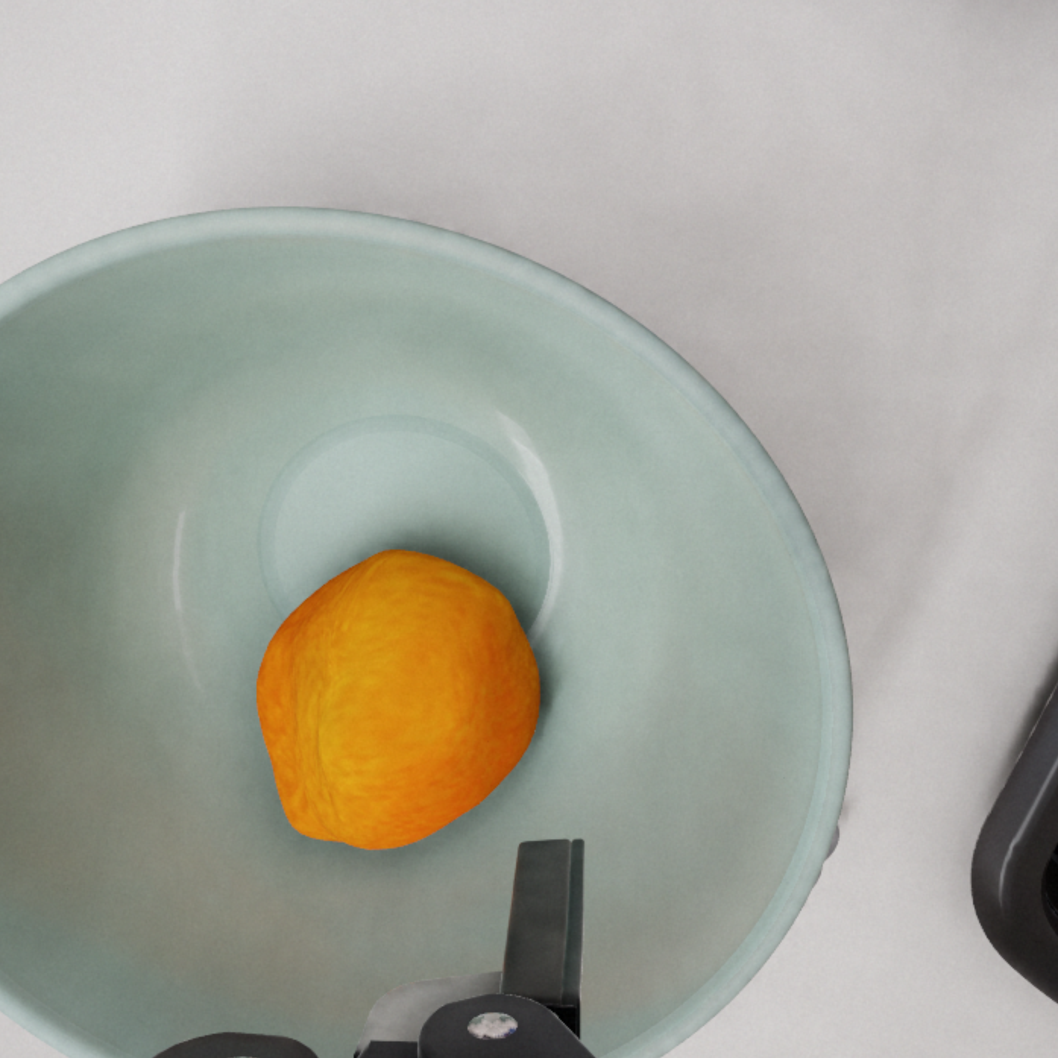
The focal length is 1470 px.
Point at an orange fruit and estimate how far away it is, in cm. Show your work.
Location: (357, 749)
Edges: (271, 760), (524, 633)
Apparent span = sqrt((524 - 271)^2 + (760 - 633)^2) = 283 px
Real span ≈ 5.6 cm
Distance = focal length * real span / apparent span = 1470 * 5.6 / 283 = 29.1 cm
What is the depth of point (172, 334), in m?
0.259
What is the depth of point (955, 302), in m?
0.298
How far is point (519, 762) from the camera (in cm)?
31.6
